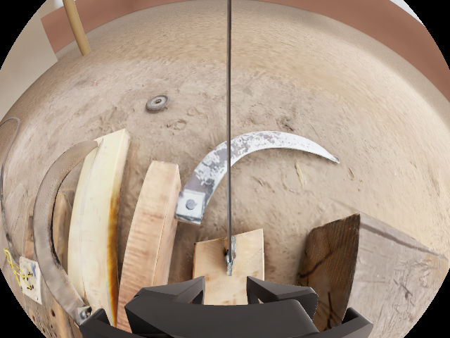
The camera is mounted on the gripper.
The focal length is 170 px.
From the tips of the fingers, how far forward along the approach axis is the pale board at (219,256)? Looks like 52 mm.
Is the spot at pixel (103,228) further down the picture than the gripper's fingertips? No.
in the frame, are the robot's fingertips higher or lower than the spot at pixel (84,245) The robot's fingertips are lower in the frame.
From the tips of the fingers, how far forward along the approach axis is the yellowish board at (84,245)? Looks like 43 mm.
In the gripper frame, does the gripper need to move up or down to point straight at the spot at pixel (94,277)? Go down.
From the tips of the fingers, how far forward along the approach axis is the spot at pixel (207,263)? Looks like 48 mm.
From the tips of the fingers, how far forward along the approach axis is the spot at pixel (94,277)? Looks like 27 mm.
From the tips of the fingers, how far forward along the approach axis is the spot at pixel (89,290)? Looks like 18 mm.
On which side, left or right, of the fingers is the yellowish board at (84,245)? I'd say left.
